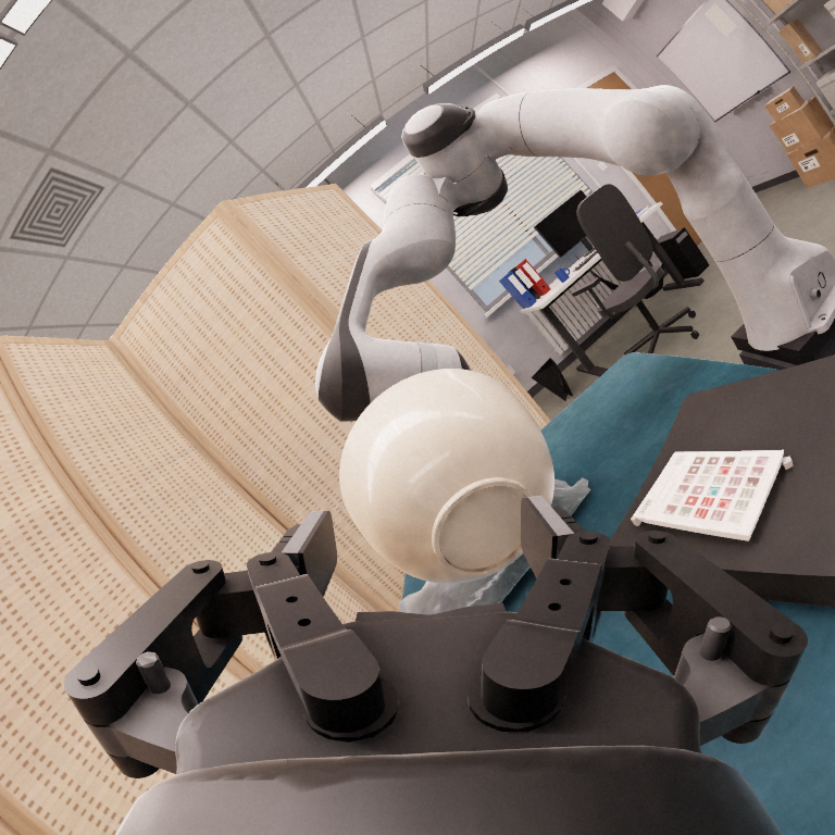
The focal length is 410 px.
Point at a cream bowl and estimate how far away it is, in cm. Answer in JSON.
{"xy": [415, 451], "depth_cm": 17.3}
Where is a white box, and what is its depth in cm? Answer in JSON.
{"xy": [710, 505], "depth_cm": 30.4}
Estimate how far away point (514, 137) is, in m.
0.50
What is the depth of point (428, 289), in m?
1.31
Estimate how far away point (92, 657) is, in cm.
5.3
